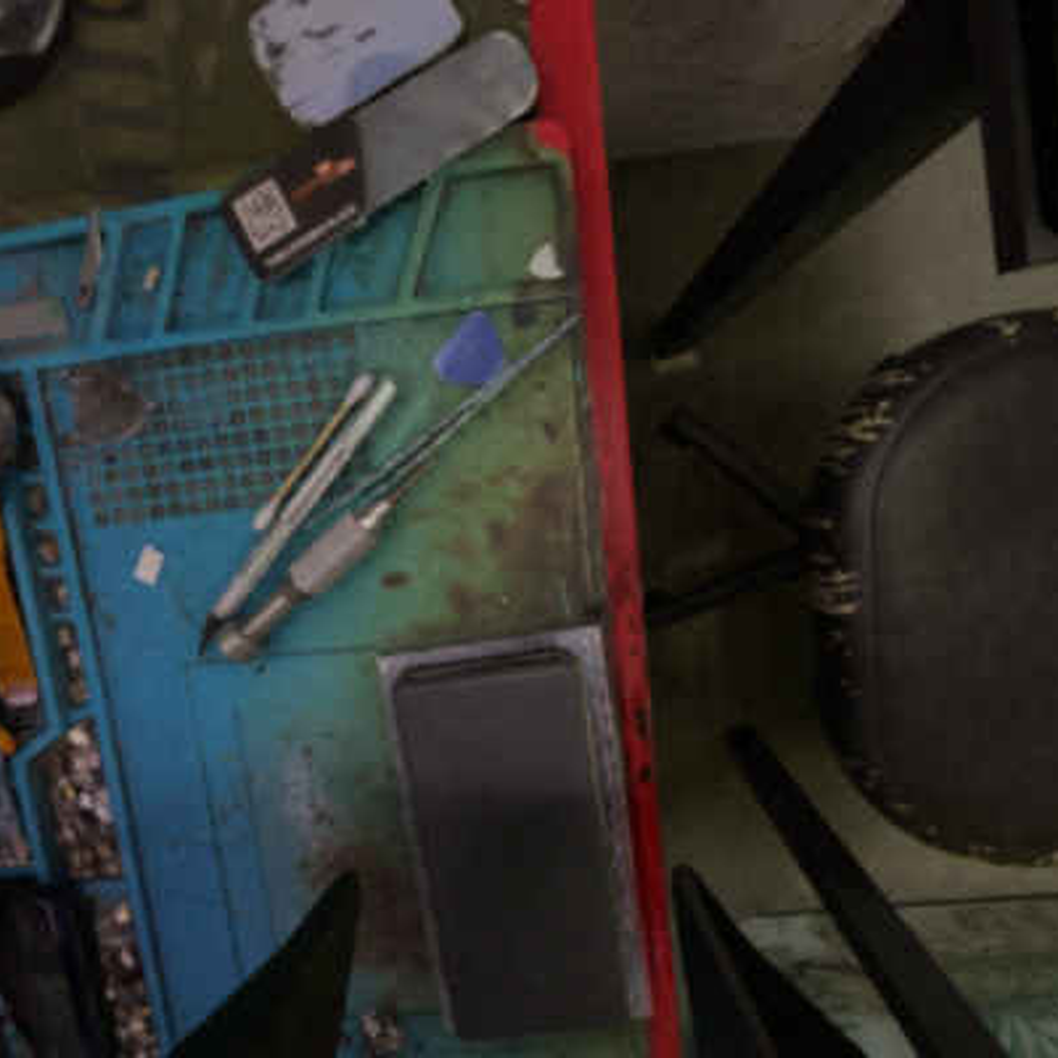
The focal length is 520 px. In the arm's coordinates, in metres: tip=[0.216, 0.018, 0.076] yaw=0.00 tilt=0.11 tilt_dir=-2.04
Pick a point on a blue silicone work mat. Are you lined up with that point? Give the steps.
Blue silicone work mat: at (234, 794)
Going straight down, the gripper lands at: (527, 794)
Offset right in the picture ~ -0.126 m
Offset up in the picture ~ -0.016 m
Picture right, in the arm's axes = (cos(yaw), sin(yaw)) = (cos(0.00), sin(0.00)) = (1.000, 0.000)
Picture up, in the arm's axes = (-sin(yaw), cos(yaw)) = (0.000, 1.000)
Move = offset right * picture right + offset up * picture up = -0.126 * (1.000, 0.000) + (-0.016) * (0.000, 1.000) = (-0.126, -0.016) m
Target = tip + move = (0.216, 0.018) + (-0.126, -0.016) = (0.090, 0.002) m
Distance to move = sqrt((-0.126)**2 + (-0.016)**2) = 0.127 m
Lined up (within 0.02 m)? 0.127 >= 0.02, so no
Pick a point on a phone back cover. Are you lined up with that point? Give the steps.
Phone back cover: at (493, 845)
Going straight down, the gripper lands at: (527, 794)
Offset right in the picture ~ -0.013 m
Offset up in the picture ~ -0.021 m
Picture right, in the arm's axes = (cos(yaw), sin(yaw)) = (cos(0.00), sin(0.00)) = (1.000, 0.000)
Picture up, in the arm's axes = (-sin(yaw), cos(yaw)) = (0.000, 1.000)
Move = offset right * picture right + offset up * picture up = -0.013 * (1.000, 0.000) + (-0.021) * (0.000, 1.000) = (-0.013, -0.021) m
Target = tip + move = (0.216, 0.018) + (-0.013, -0.021) = (0.203, -0.003) m
Distance to move = sqrt((-0.013)**2 + (-0.021)**2) = 0.025 m
Lined up (within 0.02 m)? 0.025 >= 0.02, so no
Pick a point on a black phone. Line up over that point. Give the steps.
Black phone: at (33, 974)
Going straight down, the gripper lands at: (527, 794)
Offset right in the picture ~ -0.206 m
Offset up in the picture ~ -0.088 m
Picture right, in the arm's axes = (cos(yaw), sin(yaw)) = (cos(0.00), sin(0.00)) = (1.000, 0.000)
Picture up, in the arm's axes = (-sin(yaw), cos(yaw)) = (0.000, 1.000)
Move = offset right * picture right + offset up * picture up = -0.206 * (1.000, 0.000) + (-0.088) * (0.000, 1.000) = (-0.206, -0.088) m
Target = tip + move = (0.216, 0.018) + (-0.206, -0.088) = (0.010, -0.070) m
Distance to move = sqrt((-0.206)**2 + (-0.088)**2) = 0.224 m
Lined up to begin with (within 0.02 m)? 0.224 >= 0.02, so no
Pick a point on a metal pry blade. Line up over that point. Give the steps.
Metal pry blade: at (279, 218)
Going straight down, the gripper lands at: (527, 794)
Offset right in the picture ~ -0.088 m
Offset up in the picture ~ 0.210 m
Picture right, in the arm's axes = (cos(yaw), sin(yaw)) = (cos(0.00), sin(0.00)) = (1.000, 0.000)
Picture up, in the arm's axes = (-sin(yaw), cos(yaw)) = (0.000, 1.000)
Move = offset right * picture right + offset up * picture up = -0.088 * (1.000, 0.000) + 0.210 * (0.000, 1.000) = (-0.088, 0.210) m
Target = tip + move = (0.216, 0.018) + (-0.088, 0.210) = (0.128, 0.228) m
Distance to move = sqrt((-0.088)**2 + 0.210**2) = 0.228 m
Lined up to begin with (within 0.02 m)? 0.228 >= 0.02, so no
